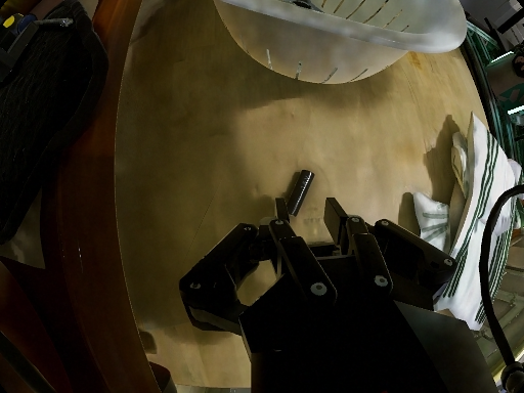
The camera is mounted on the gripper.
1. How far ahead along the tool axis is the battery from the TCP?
0.051 m
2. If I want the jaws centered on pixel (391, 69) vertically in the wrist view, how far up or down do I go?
up by 0.149 m
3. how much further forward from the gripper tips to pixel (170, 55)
0.148 m
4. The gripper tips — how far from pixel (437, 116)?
0.271 m
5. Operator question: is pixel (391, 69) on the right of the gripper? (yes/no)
yes
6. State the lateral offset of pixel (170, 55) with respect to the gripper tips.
left by 0.159 m
